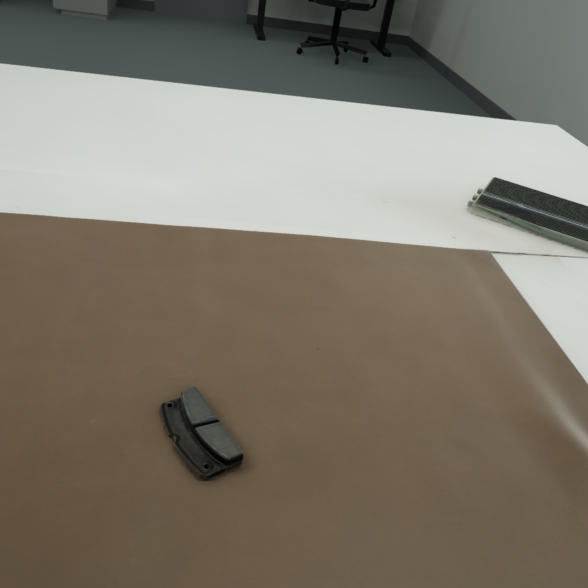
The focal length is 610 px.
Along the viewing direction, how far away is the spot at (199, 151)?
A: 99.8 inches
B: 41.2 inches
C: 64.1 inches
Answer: B: 41.2 inches
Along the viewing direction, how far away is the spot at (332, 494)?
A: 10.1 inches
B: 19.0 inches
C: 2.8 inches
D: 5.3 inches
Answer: B: 19.0 inches
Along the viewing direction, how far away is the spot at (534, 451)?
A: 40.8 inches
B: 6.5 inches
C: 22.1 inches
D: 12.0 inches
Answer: C: 22.1 inches
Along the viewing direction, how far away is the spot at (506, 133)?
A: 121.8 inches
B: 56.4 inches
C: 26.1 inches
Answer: B: 56.4 inches
